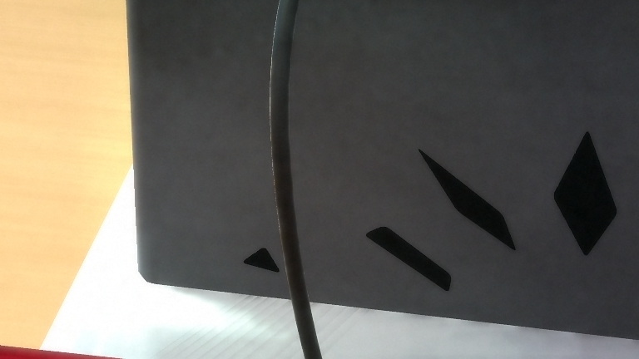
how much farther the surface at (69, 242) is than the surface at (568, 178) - 106.5 centimetres
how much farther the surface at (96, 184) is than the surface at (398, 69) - 119.2 centimetres
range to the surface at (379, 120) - 42.1 centimetres
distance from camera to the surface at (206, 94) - 42.4 centimetres
